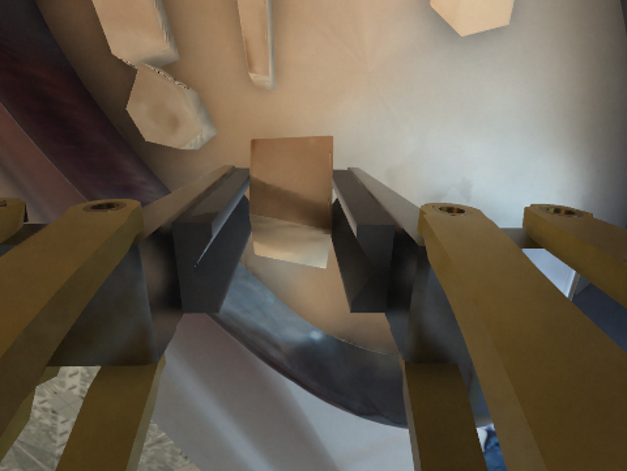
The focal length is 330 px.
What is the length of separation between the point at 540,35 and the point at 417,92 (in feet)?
0.207

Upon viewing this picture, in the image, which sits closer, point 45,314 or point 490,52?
point 45,314

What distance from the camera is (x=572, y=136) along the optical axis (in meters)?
0.178

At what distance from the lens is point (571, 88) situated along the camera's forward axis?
170mm

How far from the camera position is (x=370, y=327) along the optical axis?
0.692ft

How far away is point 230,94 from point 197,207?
0.108 m

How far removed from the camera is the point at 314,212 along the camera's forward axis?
0.111 meters

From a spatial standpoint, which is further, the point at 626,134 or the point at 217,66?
the point at 626,134

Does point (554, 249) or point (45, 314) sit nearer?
point (45, 314)

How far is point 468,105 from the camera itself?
0.170 meters

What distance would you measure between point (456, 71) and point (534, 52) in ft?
0.129

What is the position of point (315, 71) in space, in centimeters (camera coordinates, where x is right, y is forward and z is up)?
(0.1, 15.9, 7.9)

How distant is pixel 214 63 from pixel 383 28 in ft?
0.264

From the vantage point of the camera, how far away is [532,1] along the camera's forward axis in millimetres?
155

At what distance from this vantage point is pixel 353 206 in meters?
0.077

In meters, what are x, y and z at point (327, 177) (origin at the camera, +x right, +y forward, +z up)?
(0.005, 0.112, 0.020)

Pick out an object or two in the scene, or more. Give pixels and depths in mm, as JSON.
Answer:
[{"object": "flat rectangular slab", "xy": [281, 234], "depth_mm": 118}]

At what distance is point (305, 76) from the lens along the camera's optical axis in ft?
0.523
